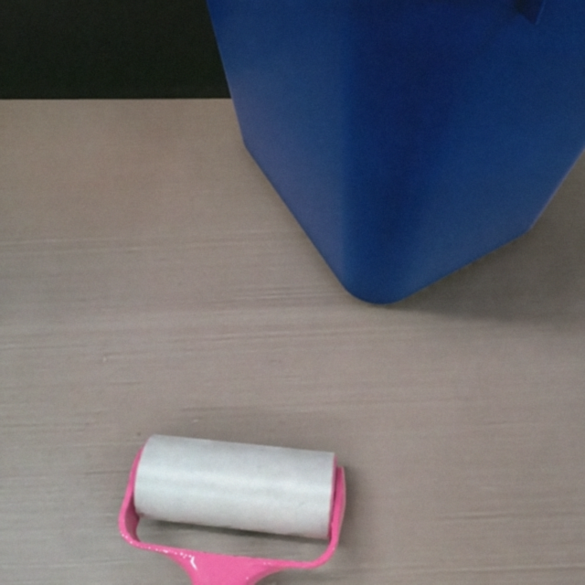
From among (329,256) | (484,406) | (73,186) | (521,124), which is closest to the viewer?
(521,124)

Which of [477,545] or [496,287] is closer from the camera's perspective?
[477,545]

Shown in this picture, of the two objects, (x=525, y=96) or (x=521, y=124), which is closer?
(x=525, y=96)

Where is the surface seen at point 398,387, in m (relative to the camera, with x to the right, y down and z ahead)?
(0.064, 0.057, 0.368)

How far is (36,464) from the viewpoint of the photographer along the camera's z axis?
355 millimetres

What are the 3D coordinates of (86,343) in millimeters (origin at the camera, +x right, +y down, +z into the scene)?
(-132, 32, 391)

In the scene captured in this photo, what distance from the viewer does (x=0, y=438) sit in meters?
0.364

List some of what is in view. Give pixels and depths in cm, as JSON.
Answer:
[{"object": "white cylindrical roll", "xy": [246, 475], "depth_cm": 30.5}, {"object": "pink lint roller handle", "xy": [255, 570], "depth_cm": 28.5}]

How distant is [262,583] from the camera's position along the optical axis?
0.320 meters

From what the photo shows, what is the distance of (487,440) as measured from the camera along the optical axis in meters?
0.351

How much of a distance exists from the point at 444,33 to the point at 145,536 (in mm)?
287

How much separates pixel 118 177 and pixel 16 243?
0.281 feet

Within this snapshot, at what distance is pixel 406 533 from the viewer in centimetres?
32.9

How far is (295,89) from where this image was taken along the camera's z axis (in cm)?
28.8

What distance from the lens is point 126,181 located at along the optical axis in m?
0.454

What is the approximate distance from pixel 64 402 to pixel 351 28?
0.277m

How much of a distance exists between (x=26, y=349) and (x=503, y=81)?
0.318 metres

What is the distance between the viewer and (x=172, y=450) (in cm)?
31.5
